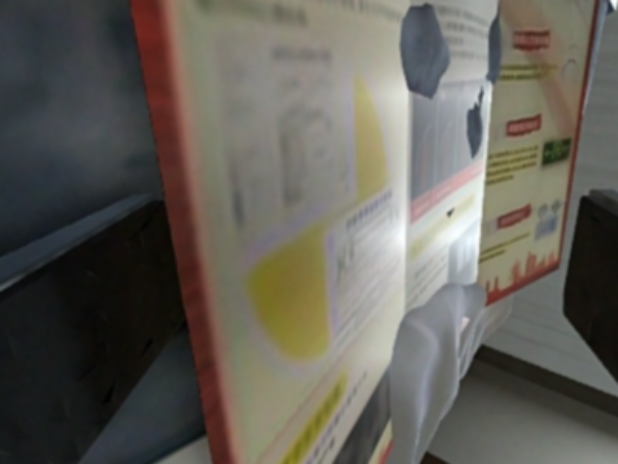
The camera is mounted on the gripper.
Q: What's the lateral misalignment of the cream brochure near (312, 62) relative to the jaws, in millimetres?
A: Left 12mm.
Q: Before grasping the point at (552, 3), does the gripper need to go left?
Options: Yes | No
A: No
Q: How should I move — left/right, up/down — so the gripper aims at the point at (338, 184), in millimetres?
A: Left 8mm / up 9mm.
